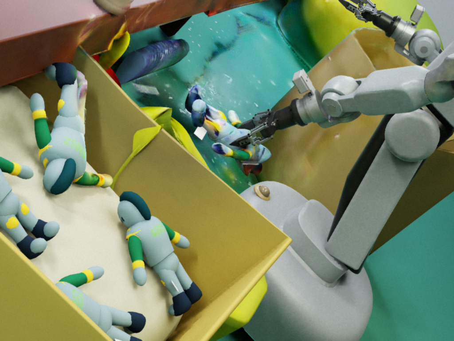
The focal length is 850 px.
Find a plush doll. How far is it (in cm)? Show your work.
Pixel: (66, 168)
Endpoints: (57, 62), (78, 184)
Size in pixels = √((78 − 57)² + (184 − 62)²) = 124 px
Real size ≈ 24.8 cm
Distance from the camera = focal length × real size / size in pixels = 850 × 24.8 / 124 = 170.0 cm
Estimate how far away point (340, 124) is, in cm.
294.2
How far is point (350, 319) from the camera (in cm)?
249.8
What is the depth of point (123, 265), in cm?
159.5
